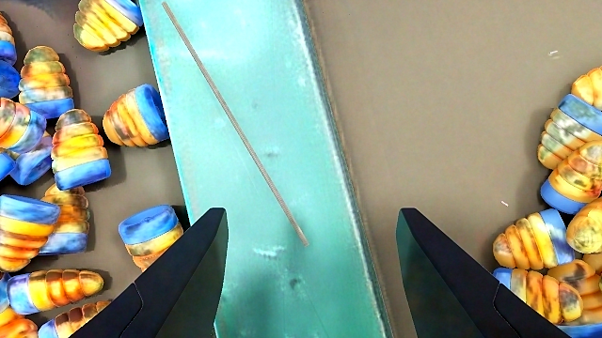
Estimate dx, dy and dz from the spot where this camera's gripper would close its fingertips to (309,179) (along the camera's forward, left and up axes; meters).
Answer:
(0.078, -0.001, 0.010)

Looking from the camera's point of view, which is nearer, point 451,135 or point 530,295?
point 530,295

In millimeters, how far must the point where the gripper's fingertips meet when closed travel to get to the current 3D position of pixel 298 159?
81

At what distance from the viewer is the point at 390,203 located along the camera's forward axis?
0.714 ft

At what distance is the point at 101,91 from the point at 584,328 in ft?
0.838

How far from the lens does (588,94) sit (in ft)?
0.687

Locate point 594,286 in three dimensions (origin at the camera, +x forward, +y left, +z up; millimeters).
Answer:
(193, -131, -53)

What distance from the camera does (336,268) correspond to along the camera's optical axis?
0.195m

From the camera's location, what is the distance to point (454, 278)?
0.087 metres

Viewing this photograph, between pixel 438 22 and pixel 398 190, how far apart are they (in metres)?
0.091

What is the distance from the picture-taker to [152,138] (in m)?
0.204

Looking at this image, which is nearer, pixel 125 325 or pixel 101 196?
pixel 125 325

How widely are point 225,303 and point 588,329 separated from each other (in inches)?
6.33

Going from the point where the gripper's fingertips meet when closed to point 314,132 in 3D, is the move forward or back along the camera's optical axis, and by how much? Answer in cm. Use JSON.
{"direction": "forward", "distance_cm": 8.0}

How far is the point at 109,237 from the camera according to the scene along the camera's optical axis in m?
0.216

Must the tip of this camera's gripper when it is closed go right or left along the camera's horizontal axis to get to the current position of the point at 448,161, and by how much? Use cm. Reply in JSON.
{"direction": "right", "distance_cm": 7.2}

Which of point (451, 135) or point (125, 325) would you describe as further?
point (451, 135)

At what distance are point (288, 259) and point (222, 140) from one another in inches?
2.44

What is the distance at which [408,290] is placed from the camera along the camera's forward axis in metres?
0.108

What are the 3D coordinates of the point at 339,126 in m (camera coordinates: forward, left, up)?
(0.221, -0.019, 0.022)

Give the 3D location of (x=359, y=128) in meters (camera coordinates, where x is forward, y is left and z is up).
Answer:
(0.221, -0.030, 0.021)

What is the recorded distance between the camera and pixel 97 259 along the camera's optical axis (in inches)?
8.47

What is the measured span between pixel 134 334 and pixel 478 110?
19.9 centimetres

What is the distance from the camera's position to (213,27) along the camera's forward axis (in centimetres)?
20.2

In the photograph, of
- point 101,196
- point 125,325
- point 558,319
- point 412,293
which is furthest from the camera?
point 101,196

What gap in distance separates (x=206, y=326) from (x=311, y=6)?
0.177 m

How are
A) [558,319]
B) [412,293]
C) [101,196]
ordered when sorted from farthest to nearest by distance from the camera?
[101,196] > [558,319] > [412,293]
